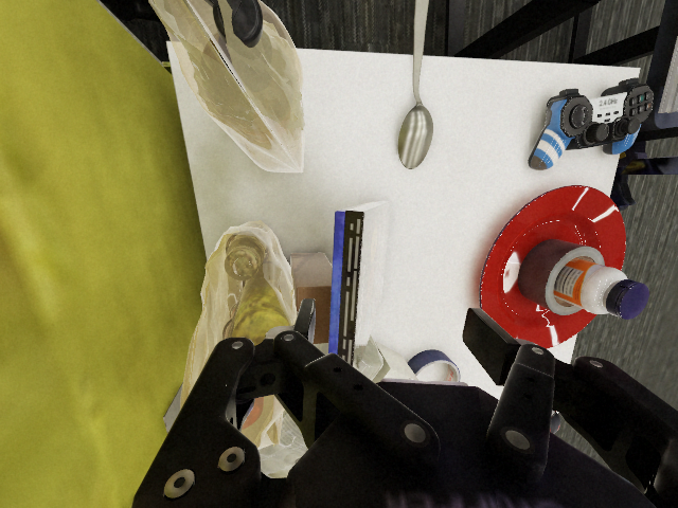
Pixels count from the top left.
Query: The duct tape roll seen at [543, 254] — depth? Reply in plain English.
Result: That's 0.380 meters.
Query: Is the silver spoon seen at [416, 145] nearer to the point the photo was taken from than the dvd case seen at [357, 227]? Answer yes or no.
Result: no
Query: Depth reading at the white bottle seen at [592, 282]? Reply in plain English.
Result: Estimated at 0.331 meters.
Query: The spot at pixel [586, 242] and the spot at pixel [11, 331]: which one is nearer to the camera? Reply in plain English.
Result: The spot at pixel [11, 331], I think.
